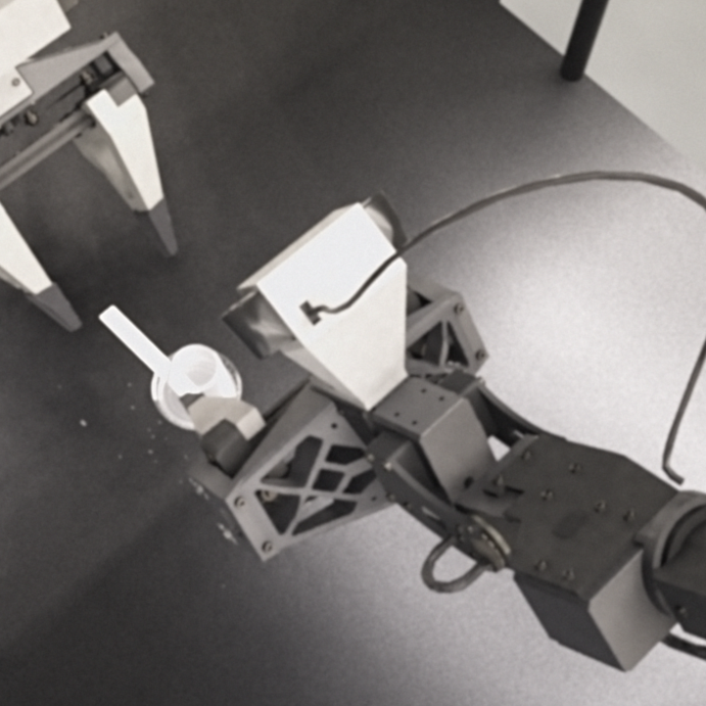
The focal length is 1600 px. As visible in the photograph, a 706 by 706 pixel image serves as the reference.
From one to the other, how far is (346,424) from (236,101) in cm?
34.9

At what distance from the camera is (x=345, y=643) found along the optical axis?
0.851 meters

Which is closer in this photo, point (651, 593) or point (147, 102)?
point (651, 593)

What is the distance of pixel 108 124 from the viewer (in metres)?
0.831

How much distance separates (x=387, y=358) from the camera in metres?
0.676

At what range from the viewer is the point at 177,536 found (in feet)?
2.852

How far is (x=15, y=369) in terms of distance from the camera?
905 millimetres

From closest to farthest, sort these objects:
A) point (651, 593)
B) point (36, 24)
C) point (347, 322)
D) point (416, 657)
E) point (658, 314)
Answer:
1. point (651, 593)
2. point (347, 322)
3. point (36, 24)
4. point (416, 657)
5. point (658, 314)

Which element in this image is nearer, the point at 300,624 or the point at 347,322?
the point at 347,322

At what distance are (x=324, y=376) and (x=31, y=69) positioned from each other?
261mm

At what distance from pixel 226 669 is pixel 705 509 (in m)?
0.360

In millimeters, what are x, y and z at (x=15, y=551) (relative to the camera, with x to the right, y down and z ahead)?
(-182, 107, 860)

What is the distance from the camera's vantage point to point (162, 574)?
0.860 meters

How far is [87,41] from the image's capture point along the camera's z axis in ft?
3.289

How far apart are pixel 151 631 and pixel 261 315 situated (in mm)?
275

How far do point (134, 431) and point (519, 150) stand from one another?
0.297 meters

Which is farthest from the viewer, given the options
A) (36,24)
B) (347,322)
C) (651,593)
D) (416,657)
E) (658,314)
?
(658,314)

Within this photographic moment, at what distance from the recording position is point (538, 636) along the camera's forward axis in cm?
86.0

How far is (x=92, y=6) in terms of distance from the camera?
1014 mm

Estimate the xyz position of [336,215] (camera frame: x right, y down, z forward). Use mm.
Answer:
(-7, -57, 663)

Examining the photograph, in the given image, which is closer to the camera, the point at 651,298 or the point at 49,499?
the point at 49,499

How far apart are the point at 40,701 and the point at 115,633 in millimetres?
52

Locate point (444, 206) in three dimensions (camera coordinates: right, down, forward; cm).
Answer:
(5.5, -8.8, 96.9)
